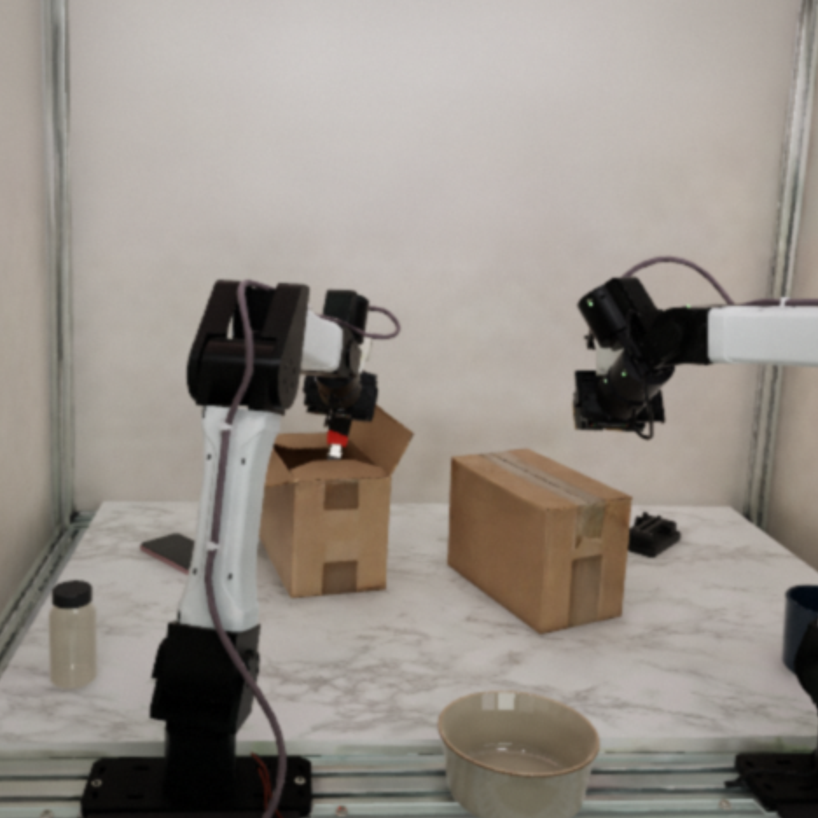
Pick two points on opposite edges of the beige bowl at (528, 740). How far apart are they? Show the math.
True span ≈ 13.3 cm
Edge pixels: (440, 736), (588, 782)
Span in pixels = √((588 − 440)² + (782 − 736)²) = 155 px
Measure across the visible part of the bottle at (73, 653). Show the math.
True span ≈ 8.9 cm
Edge pixels: (73, 608), (73, 688)
Span in pixels = 688 − 608 = 80 px
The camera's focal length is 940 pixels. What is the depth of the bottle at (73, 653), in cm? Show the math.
Distance = focal length × true span / span in pixels = 940 × 8.9 / 80 = 104.6 cm
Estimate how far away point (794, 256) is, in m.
1.586
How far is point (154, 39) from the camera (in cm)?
149.0
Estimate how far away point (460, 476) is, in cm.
133.1
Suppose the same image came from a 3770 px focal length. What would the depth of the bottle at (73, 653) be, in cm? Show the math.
Distance = focal length × true span / span in pixels = 3770 × 8.9 / 80 = 419.4 cm
